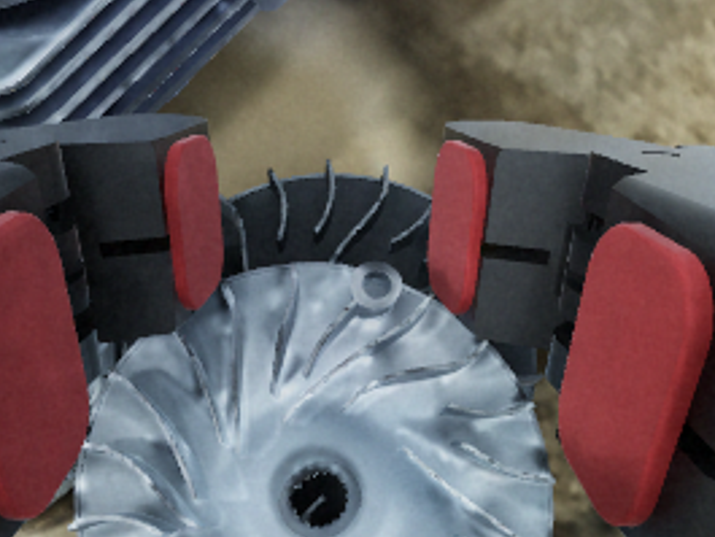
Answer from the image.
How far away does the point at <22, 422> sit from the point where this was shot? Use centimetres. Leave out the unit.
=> 7.0
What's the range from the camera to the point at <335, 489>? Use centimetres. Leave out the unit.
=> 17.1
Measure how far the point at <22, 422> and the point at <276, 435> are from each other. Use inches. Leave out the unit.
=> 3.9
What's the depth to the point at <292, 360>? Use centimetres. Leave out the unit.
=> 17.0
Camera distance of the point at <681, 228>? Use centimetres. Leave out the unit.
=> 7.1
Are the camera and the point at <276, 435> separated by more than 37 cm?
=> No
